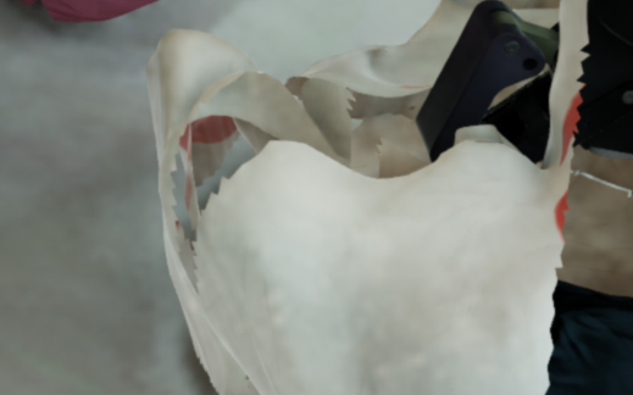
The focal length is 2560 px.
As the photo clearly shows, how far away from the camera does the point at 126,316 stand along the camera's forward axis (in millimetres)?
995

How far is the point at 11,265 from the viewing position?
100.2 centimetres

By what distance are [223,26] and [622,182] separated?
0.208 meters

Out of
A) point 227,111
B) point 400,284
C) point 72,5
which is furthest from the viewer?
point 72,5

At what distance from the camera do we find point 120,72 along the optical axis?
1.153 metres

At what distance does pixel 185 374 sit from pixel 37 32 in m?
0.249

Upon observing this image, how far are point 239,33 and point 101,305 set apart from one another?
0.254m

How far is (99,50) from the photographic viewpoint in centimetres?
116.4

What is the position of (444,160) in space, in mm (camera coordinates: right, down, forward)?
(40, -12, 808)

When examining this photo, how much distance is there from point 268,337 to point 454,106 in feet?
0.482

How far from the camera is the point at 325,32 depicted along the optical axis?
4.072 ft

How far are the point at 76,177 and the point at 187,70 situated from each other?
223mm

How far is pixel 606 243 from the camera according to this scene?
1.138 metres

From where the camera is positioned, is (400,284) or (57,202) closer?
(400,284)

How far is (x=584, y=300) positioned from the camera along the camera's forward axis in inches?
41.31

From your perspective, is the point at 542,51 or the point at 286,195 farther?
the point at 542,51

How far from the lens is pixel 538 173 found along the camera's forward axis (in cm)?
80.2

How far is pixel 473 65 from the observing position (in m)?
0.910

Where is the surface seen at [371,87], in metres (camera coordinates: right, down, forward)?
(0.024, -0.047, 1.098)

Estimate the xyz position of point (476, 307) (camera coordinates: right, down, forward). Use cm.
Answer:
(4.7, 3.2, 74.6)

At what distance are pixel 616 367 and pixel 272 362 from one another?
9.16 inches

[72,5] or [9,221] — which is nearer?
[9,221]

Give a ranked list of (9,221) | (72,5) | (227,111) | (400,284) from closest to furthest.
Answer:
(400,284) → (227,111) → (9,221) → (72,5)
